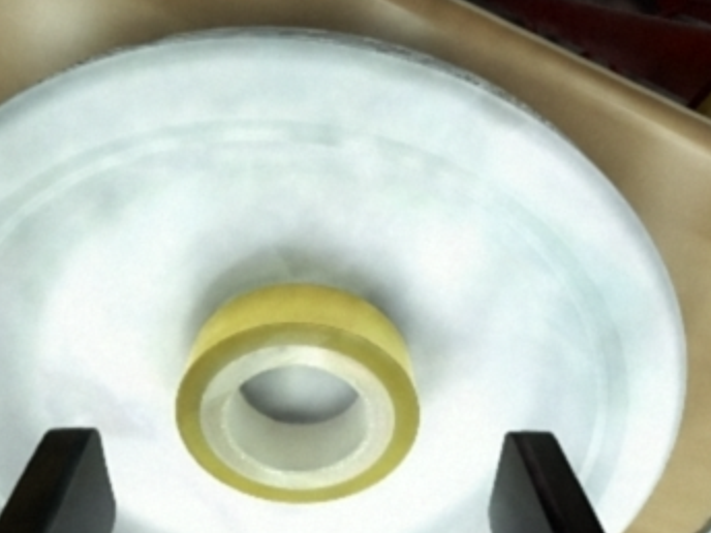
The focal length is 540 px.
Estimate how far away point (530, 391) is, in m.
0.115
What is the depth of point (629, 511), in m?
0.110
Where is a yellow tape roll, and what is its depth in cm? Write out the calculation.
Pixel: (288, 323)
Endpoints: (177, 393), (416, 393)
Size in the image = 416 - 177 = 239 px
Actual size ~ 4.4 cm
Depth = focal length * actual size / size in the image = 540 * 4.4 / 239 = 9.9 cm
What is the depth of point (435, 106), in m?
0.075
